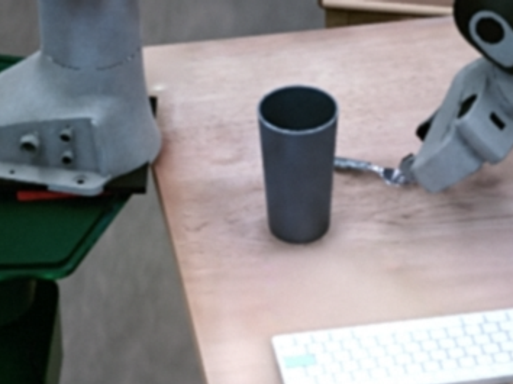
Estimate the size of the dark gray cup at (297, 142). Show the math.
Physical size ≈ 17.4 cm
Edge pixels: (297, 84), (297, 244)
Apparent size = 244 - 84 = 160 px
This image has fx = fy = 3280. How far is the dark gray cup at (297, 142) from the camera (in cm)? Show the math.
Distance from the camera = focal length × physical size / apparent size = 3280 × 17.4 / 160 = 356.7 cm
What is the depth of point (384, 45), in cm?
382.2
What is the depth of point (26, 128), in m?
3.58
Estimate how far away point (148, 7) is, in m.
5.19
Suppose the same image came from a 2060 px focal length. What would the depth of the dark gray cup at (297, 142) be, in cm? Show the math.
Distance from the camera = focal length × physical size / apparent size = 2060 × 17.4 / 160 = 224.0 cm
